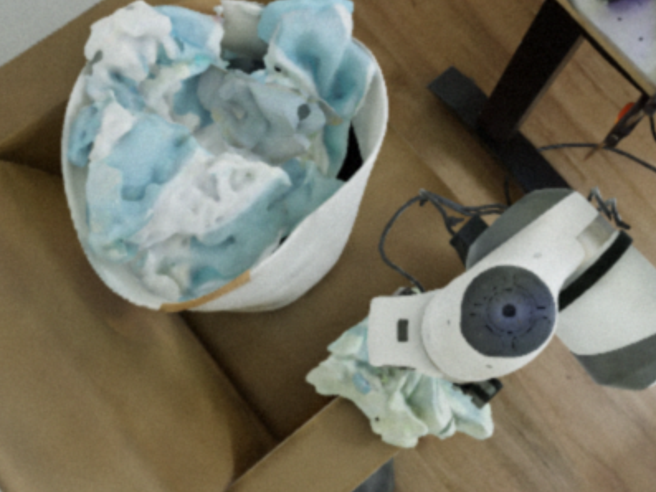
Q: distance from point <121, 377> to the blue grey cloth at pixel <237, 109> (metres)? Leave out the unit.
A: 0.366
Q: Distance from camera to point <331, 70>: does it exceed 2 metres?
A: no
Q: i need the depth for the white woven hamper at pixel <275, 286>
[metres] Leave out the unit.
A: 1.129
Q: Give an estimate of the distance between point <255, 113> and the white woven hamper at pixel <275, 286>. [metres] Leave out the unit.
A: 0.243
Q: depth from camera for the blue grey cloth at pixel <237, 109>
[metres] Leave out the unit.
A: 1.051
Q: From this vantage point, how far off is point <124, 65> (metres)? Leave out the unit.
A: 1.013
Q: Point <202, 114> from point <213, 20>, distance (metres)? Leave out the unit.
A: 0.127
